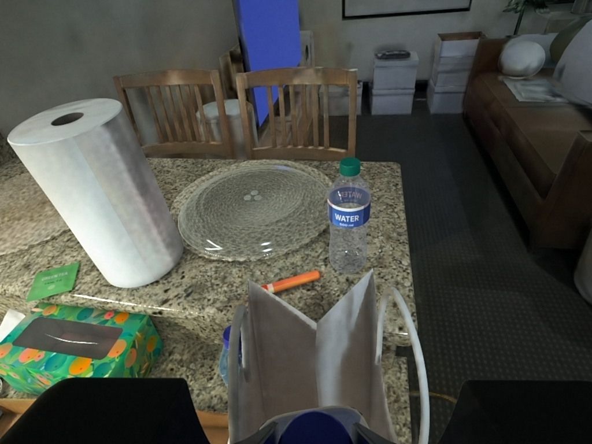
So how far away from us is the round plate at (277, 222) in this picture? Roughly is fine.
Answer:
65 centimeters
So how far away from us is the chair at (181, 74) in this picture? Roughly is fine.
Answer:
139 centimeters
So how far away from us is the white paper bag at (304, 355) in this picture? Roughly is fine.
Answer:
31 centimeters
